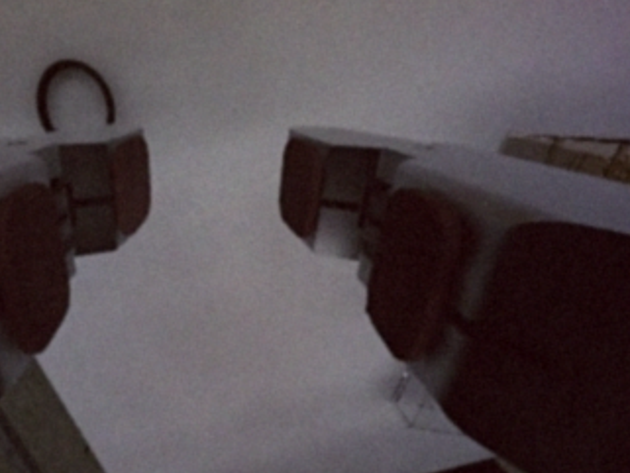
### I'd like to know the distance between the dark ring at (44, 79) and point (422, 466). I need it in m. Round it.
0.41 m.

### Guess how far the dark ring at (44, 79) is from the lens. I need it in m. Round it.
0.17 m.

### I'd like to know the distance between point (273, 136) and point (440, 452). I need it in m. Round it.
0.30 m.

### From the camera's point of view, is point (148, 256) or point (236, 356) farther away?
Point (236, 356).

### Guess how far point (422, 466) is from the lens. I need it in m. Round it.
0.36 m.

### Report the depth value at point (440, 452). I need it in m. Round it.
0.36 m.

